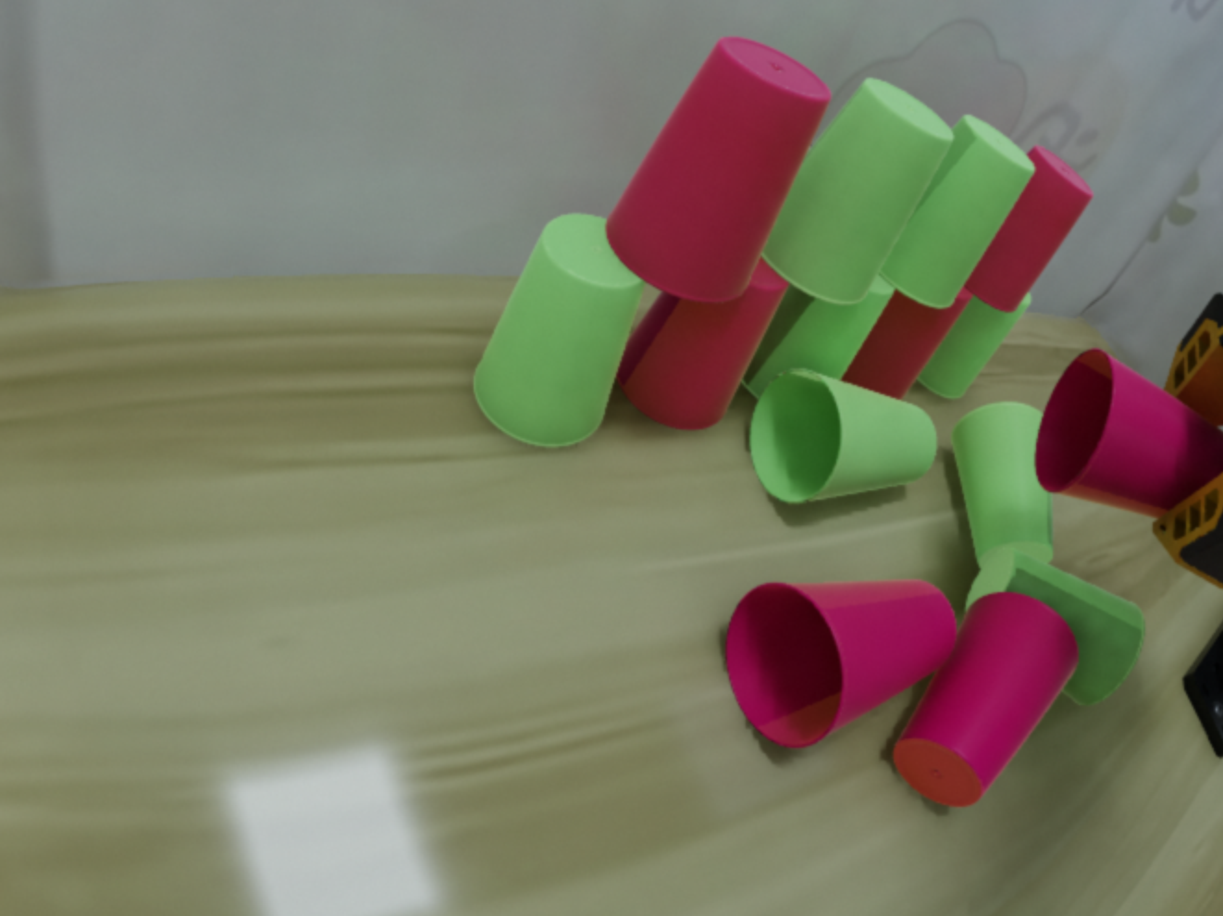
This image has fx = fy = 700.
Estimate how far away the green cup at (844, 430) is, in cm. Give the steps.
Actual size: about 5.5 cm
Endpoints: (822, 499), (860, 386)
Apparent size = sqrt((860 - 822)^2 + (499 - 386)^2) = 119 px
Distance from the camera = focal length * actual size / apparent size = 700 * 5.5 / 119 = 32.4 cm
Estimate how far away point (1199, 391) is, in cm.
23.4
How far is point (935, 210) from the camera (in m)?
0.29
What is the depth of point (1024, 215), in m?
0.32
